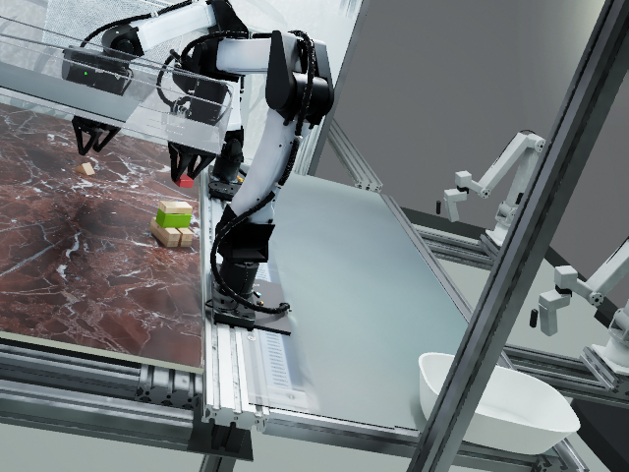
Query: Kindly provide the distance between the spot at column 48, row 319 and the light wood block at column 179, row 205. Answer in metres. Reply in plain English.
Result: I'd say 0.43 m.
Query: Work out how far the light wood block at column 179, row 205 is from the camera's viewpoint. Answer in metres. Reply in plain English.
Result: Around 1.43 m.
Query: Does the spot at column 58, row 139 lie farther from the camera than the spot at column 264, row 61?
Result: yes
